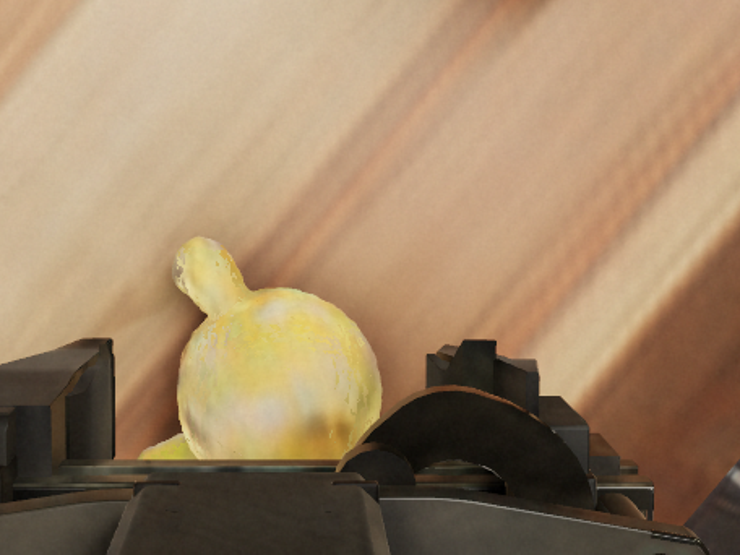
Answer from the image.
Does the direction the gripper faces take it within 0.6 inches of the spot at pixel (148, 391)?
no

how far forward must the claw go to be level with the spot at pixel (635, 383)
2.1 inches

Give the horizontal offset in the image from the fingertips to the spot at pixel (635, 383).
right 3.1 inches

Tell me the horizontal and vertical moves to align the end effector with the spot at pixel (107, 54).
left 1.4 inches / up 2.4 inches

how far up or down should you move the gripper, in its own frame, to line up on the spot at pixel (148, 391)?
down 0.4 inches

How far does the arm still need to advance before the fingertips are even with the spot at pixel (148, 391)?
2.1 inches

